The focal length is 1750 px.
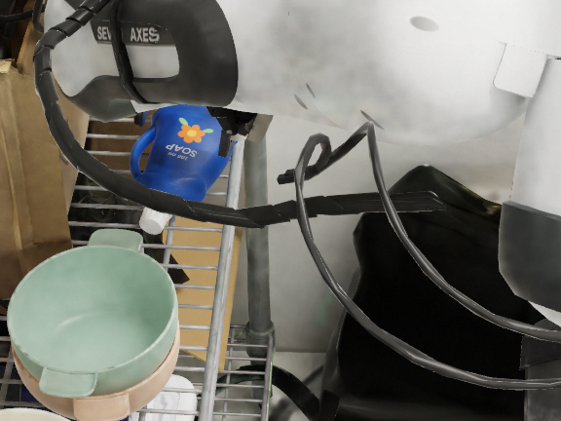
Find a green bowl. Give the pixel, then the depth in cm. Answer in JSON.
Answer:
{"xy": [55, 317], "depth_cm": 127.2}

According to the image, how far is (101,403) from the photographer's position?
119.9 cm

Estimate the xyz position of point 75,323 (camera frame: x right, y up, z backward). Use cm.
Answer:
(-15.0, -8.2, -127.7)

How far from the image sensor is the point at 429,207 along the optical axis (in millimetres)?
798

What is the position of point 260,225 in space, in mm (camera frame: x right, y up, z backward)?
(-9, -7, -831)

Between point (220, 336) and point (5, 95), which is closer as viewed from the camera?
point (5, 95)

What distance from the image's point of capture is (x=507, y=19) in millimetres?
738

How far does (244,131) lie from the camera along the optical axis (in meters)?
1.318

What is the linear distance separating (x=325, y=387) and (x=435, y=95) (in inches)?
51.07

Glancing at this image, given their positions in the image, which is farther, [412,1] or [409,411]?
[409,411]

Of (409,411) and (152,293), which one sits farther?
(409,411)

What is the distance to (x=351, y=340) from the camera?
1923 mm

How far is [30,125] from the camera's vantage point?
122.9cm

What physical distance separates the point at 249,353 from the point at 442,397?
0.887 feet

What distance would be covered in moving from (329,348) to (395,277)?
0.609ft

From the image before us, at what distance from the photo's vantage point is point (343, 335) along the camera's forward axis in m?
1.928

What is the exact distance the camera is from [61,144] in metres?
0.881

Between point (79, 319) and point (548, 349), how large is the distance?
0.341 meters
